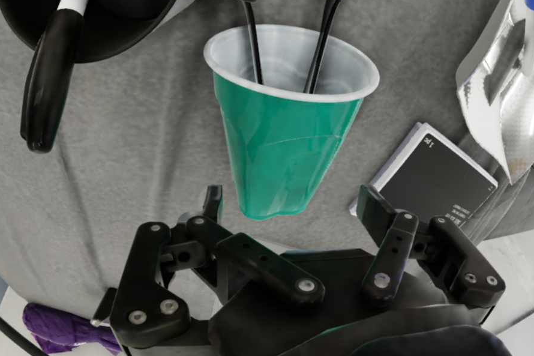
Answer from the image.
**Question:** What tool-frame translation puts the tip on the surface at [149, 125]? Roughly is fine.
**Answer:** Left: 11 centimetres, up: 3 centimetres and forward: 6 centimetres.

**Question:** Tell me the gap between the fingertips and the surface at [57, 168]. Roughly is fine.
**Answer:** About 23 centimetres.

**Question:** my fingertips and the surface at [483, 235], less than 94 centimetres apart?
**Answer:** Yep.

